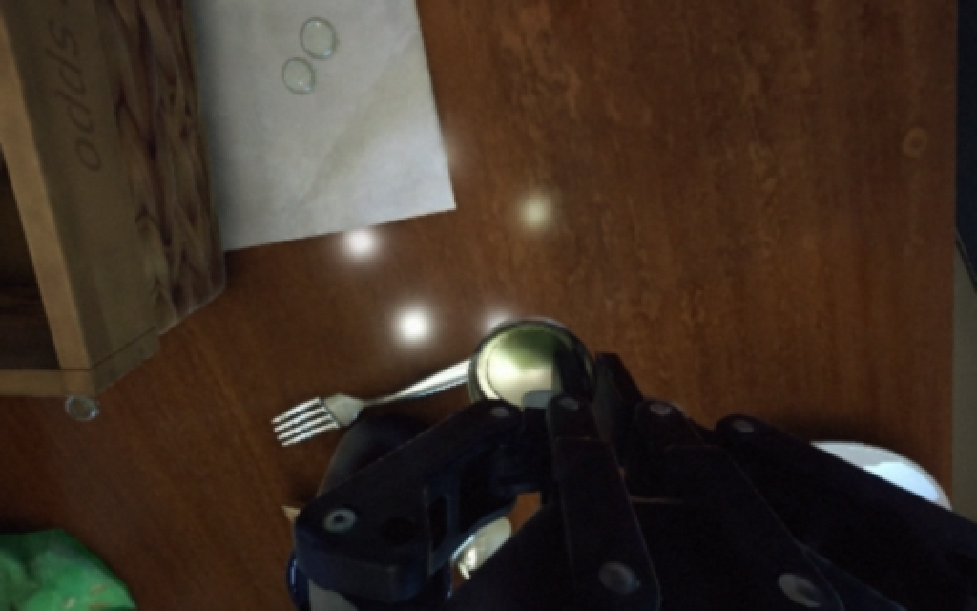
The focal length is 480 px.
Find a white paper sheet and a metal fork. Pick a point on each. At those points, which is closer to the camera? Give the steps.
White paper sheet: pixel (281, 149), depth ≈ 26.4 cm
Metal fork: pixel (336, 411), depth ≈ 31.4 cm
Comparison: 26.4 < 31.4
Answer: white paper sheet
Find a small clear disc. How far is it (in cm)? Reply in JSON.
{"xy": [323, 46], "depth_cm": 24.1}
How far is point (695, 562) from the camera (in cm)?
8.0
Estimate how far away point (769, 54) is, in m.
0.258
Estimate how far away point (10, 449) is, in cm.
31.9
